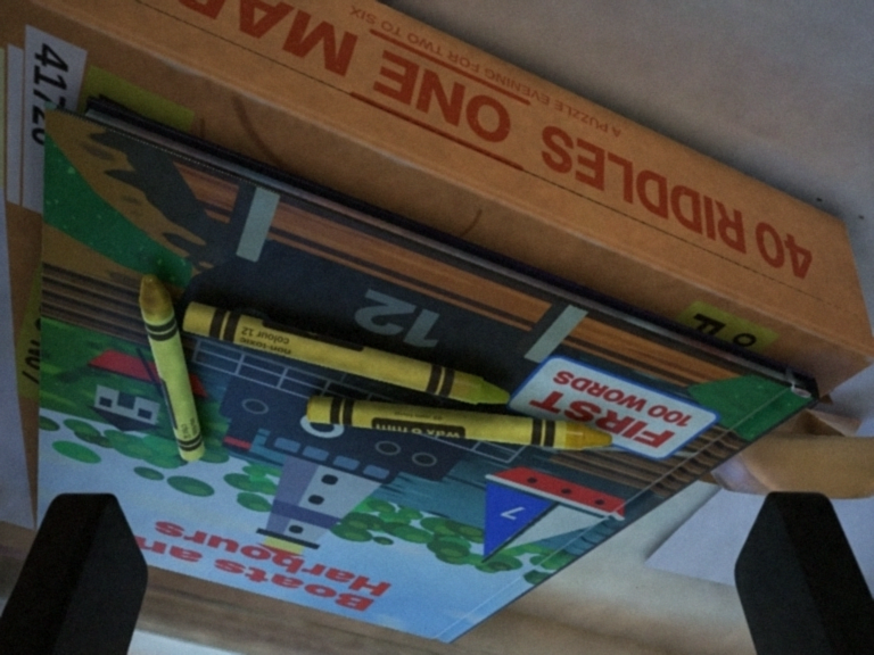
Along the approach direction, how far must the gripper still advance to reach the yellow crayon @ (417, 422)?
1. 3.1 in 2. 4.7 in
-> 1
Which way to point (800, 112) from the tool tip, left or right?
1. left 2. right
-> 2
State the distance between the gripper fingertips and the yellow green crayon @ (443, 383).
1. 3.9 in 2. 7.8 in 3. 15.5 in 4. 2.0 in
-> 1
